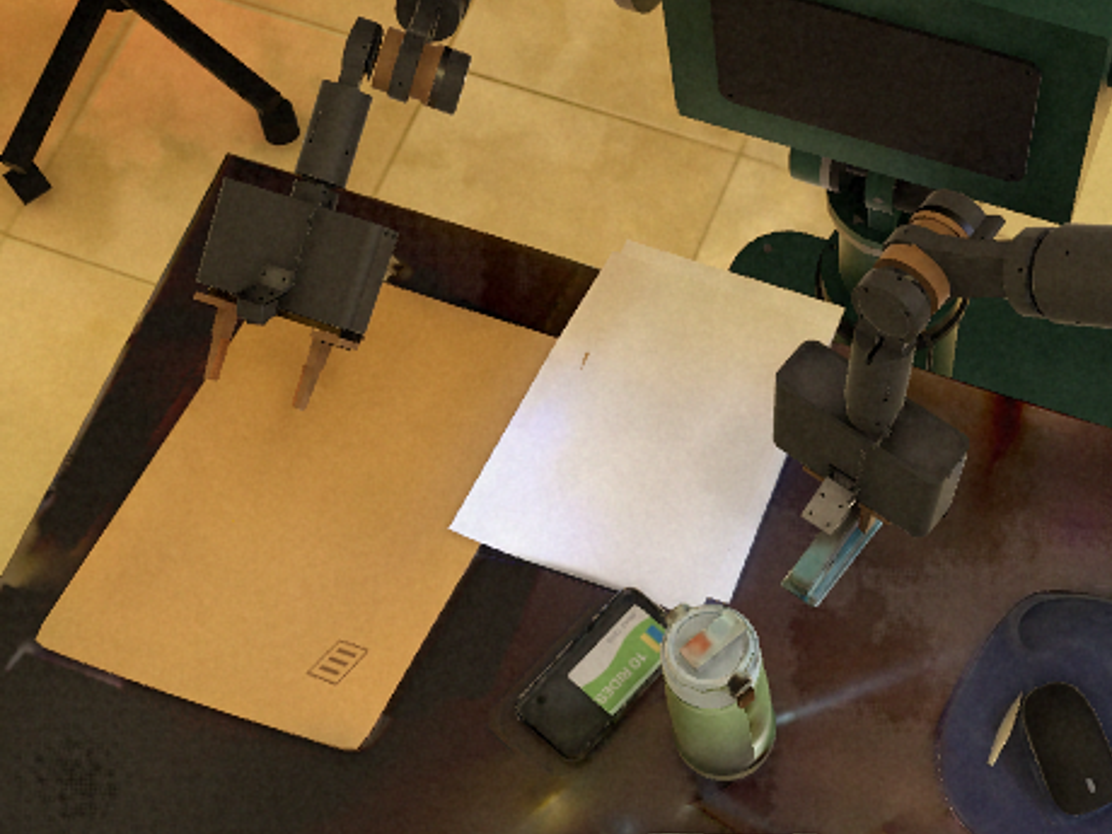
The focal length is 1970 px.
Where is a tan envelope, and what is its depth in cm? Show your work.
Position in the image: (271, 523)
Opposite edges: (194, 700), (428, 297)
Size in the image = sqrt((428 - 194)^2 + (700 - 297)^2) = 466 px
True size: about 40.9 cm
Depth = focal length * true size / size in the image = 1970 * 40.9 / 466 = 172.9 cm
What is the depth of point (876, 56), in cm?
136.6
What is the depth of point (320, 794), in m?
1.615
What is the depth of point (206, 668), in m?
1.648
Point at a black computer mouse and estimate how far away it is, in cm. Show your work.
Position in the image: (1074, 772)
Opposite edges: (1045, 684), (1095, 809)
Size in the image = sqrt((1095 - 1045)^2 + (809 - 684)^2) = 135 px
True size: about 10.8 cm
Depth = focal length * true size / size in the image = 1970 * 10.8 / 135 = 157.6 cm
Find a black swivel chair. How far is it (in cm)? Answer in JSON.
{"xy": [56, 76], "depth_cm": 264.7}
